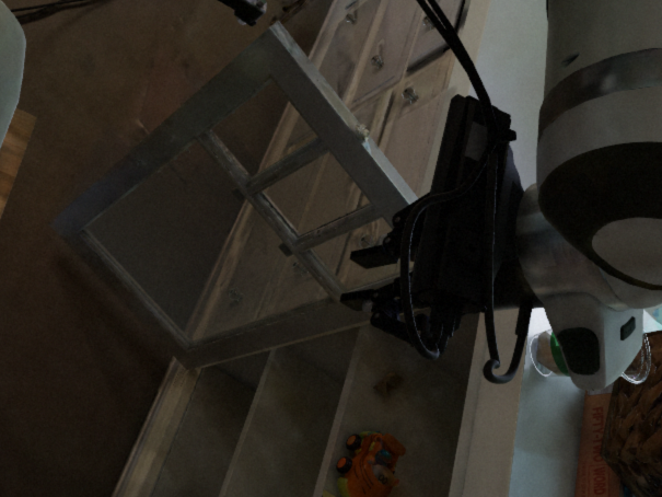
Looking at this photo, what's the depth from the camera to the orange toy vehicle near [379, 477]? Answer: About 1.082 m
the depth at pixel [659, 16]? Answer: About 0.299 m
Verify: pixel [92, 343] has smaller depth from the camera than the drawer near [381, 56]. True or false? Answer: True
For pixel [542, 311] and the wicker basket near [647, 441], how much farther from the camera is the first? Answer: About 0.157 m
